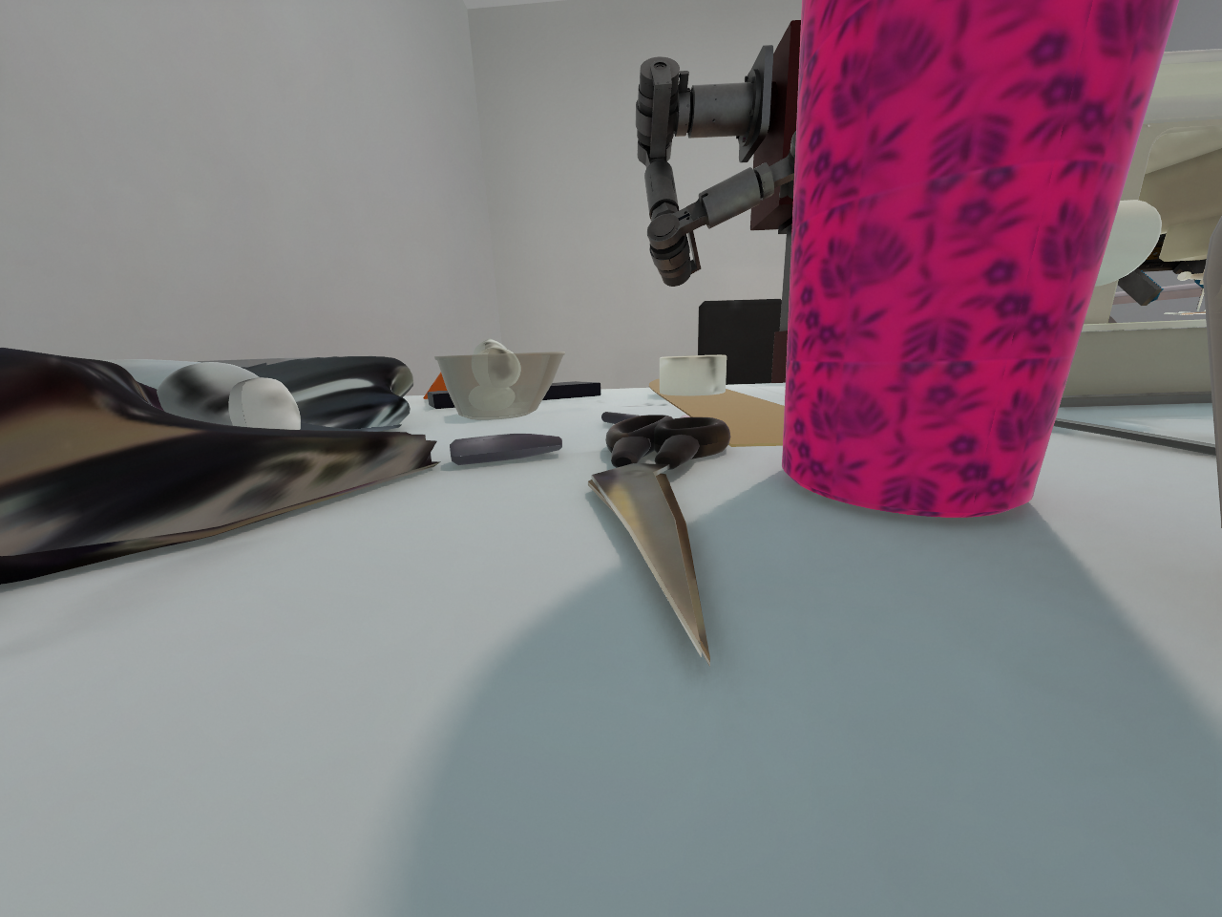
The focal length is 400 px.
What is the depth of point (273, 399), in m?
0.258
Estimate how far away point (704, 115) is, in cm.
78.4
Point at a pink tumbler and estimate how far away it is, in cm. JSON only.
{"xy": [973, 149], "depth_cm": 11.1}
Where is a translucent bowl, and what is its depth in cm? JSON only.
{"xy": [491, 393], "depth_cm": 37.0}
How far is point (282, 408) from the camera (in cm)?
26.2
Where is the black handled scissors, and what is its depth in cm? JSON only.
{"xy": [631, 481], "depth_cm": 17.0}
